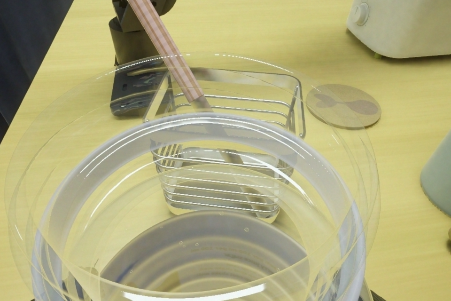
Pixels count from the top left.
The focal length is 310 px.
side shift to align with the pink striped utensil (cm) = left by 5.4
measured depth of the pink striped utensil (cm) = 22.6
